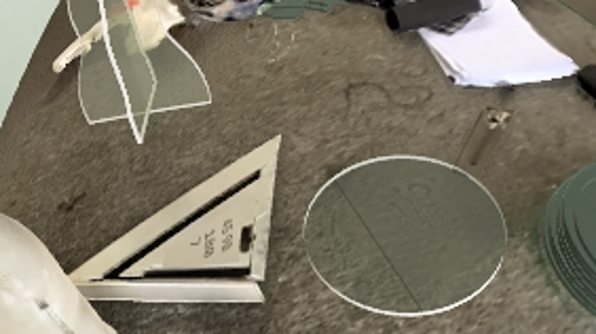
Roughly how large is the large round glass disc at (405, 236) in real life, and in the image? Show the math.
Physical size ≈ 16.9 cm
Opposite edges: (304, 236), (507, 236)
Size in the image = 507 - 304 = 203 px
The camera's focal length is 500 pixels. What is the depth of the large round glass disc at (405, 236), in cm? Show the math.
Depth = focal length · physical size / size in the image = 500 · 16.9 / 203 = 41.6 cm
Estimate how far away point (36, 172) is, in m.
0.49
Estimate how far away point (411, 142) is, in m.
0.49
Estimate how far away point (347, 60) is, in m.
0.59
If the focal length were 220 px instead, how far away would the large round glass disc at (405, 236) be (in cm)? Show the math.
Depth = focal length · physical size / size in the image = 220 · 16.9 / 203 = 18.3 cm
